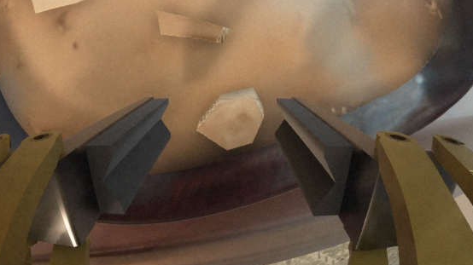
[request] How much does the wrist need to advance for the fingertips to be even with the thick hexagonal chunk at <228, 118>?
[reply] 1.5 centimetres ahead.
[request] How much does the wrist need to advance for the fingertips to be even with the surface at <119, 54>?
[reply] 2.3 centimetres ahead.
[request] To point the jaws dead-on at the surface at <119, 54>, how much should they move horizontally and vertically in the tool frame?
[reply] The gripper should go 6.0 centimetres left and 3.4 centimetres up.
